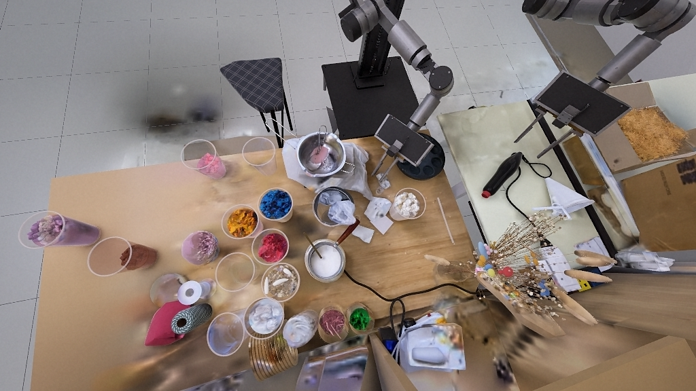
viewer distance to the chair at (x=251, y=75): 1.041m
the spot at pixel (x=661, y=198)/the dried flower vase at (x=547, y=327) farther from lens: the spot at pixel (x=661, y=198)
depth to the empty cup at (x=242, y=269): 0.690m
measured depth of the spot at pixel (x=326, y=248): 0.634m
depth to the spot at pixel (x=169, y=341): 0.608m
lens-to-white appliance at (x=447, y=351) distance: 0.578m
